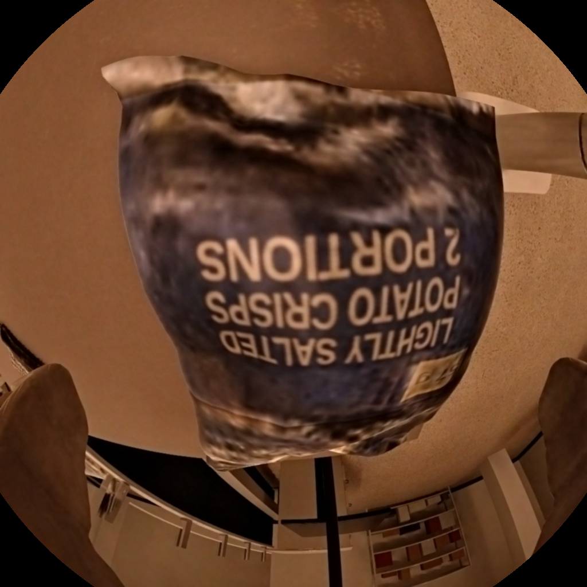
> What direction, left or right, puts the gripper in line with the point at (297, 47)?
Left
> If I'm the end effector, what's the offset to the point at (139, 286) from my fingertips?
Left by 9.0 cm, up by 2.6 cm, forward by 3.8 cm
> From the wrist camera view, is the point at (117, 413) on the gripper's left side?
Yes
> Along the approach axis only, how far from the fingertips to the point at (297, 47)?
Approx. 1.1 cm
> Along the approach axis only, how far from the fingertips to the point at (117, 413)?
Approx. 7.2 cm
> In the eye-in-hand camera, how far vertically is the point at (117, 413) from the gripper's approach line?
Down by 9.5 cm
